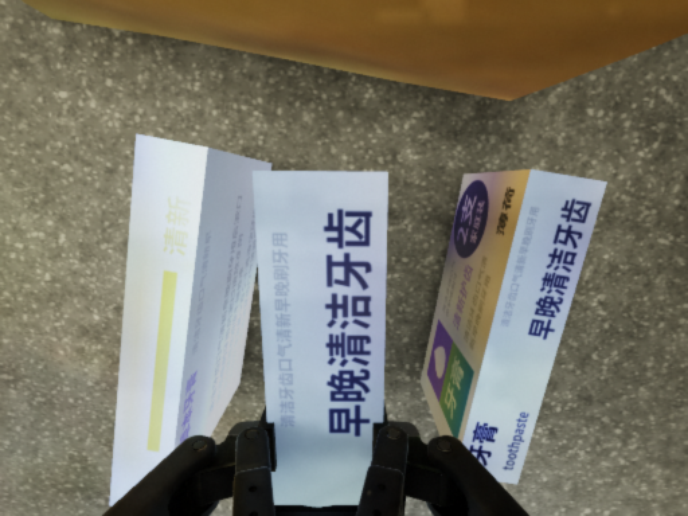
the camera and the box at pixel [329, 277] more than 100 mm apart? True or false?
Answer:
true
Give the depth of the spot at [487, 307] relative to the camera. (Unit: millimeters)
Answer:
roughly 254 mm
Please identify which of the spot at [542, 384] and the spot at [382, 496] is nearest the camera.
Answer:
the spot at [382, 496]
For the spot at [186, 346] and the spot at [282, 436], whose distance to the camera is larger?
Answer:
the spot at [186, 346]
In this picture, how far from the camera is the spot at [241, 458]? (Unit: millimeters)
Answer:
roughly 125 mm
Could you tell me how far apart the spot at [186, 346] and the box at pixel [329, 277] really are? (Unit: millimeters)
Answer:
roughly 130 mm
What's the range from the camera to the spot at [251, 211]? (Unit: millimeters)
Answer:
roughly 308 mm
